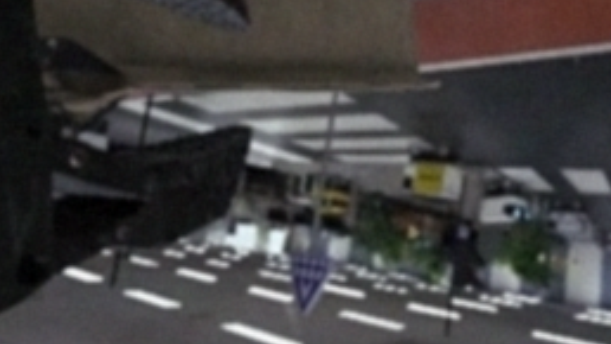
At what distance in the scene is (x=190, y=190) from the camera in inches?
5.78

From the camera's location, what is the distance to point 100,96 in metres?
0.389

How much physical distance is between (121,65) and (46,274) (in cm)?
42.1

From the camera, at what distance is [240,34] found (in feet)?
1.510

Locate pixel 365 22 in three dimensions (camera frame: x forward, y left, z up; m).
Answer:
(0.469, -0.072, 0.161)

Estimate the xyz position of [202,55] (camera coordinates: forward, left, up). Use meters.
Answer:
(0.458, 0.093, 0.114)

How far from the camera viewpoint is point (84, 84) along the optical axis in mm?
408

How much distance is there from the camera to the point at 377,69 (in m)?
0.458

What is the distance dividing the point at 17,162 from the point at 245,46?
403 millimetres

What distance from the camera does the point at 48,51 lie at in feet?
1.221

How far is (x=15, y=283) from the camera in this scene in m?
0.077

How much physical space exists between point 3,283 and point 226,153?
10.1 centimetres

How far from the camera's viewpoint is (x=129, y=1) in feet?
1.554

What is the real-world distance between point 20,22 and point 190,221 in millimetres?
82

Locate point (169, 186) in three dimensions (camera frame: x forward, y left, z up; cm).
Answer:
(13.6, 3.7, -0.5)

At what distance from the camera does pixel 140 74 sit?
423 millimetres
